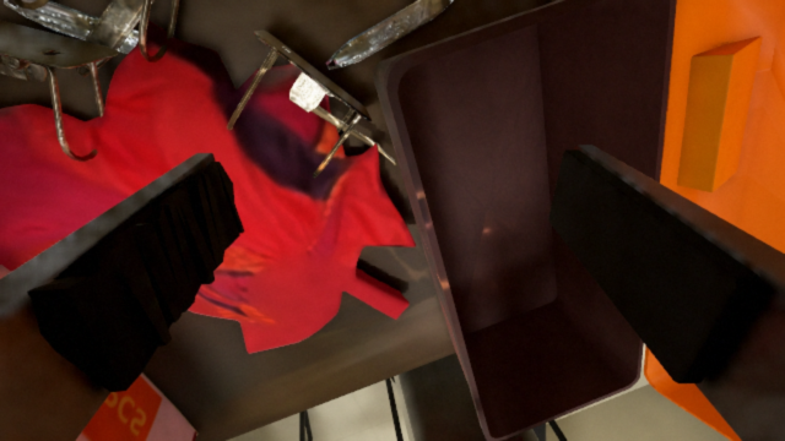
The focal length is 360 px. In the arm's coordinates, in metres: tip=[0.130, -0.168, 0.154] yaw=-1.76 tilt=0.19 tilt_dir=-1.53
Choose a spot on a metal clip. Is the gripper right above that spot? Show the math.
Metal clip: at (306, 94)
Where the gripper would land: (336, 82)
Gap right in the image ≈ -0.026 m
Gap up in the image ≈ -0.005 m
Image right, in the arm's axes = (cos(yaw), sin(yaw)) = (cos(-1.76), sin(-1.76)) = (-0.188, -0.982)
Image up, in the arm's axes = (-sin(yaw), cos(yaw)) = (0.982, -0.188)
Move = gap right * image right + gap up * image up = -0.026 * (-0.188, -0.982) + (-0.005) * (0.982, -0.188) = (0.000, 0.026) m
New position = tip + move = (0.130, -0.168) + (0.000, 0.026) = (0.130, -0.142) m
Distance to move = sqrt(0.000^2 + 0.026^2) = 0.026 m
Lined up (within 0.02 m)? 0.026 >= 0.02, so no
